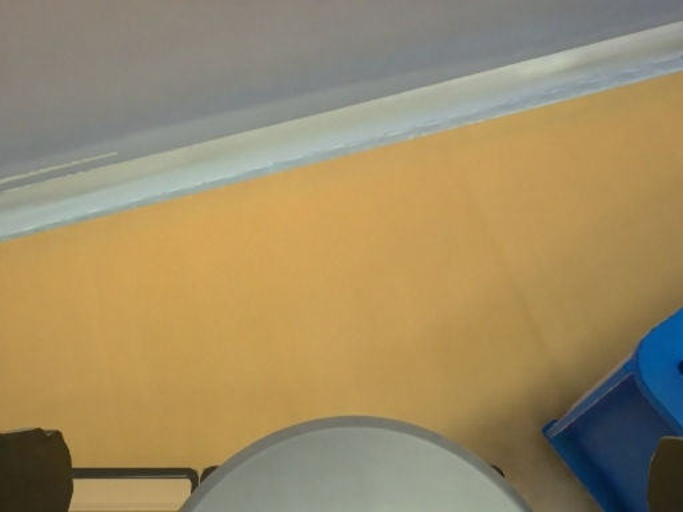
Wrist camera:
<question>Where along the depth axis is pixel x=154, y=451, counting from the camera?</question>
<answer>238 millimeters</answer>
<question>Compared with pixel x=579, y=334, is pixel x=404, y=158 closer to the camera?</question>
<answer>no</answer>
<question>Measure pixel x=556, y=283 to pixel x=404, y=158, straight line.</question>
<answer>84 millimeters</answer>
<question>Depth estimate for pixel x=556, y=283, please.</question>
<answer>268 millimeters</answer>
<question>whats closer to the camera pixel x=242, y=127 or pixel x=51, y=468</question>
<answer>pixel x=51, y=468</answer>
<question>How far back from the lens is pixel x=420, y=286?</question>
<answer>267 millimeters</answer>
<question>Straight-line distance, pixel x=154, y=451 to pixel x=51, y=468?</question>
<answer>153 millimeters</answer>
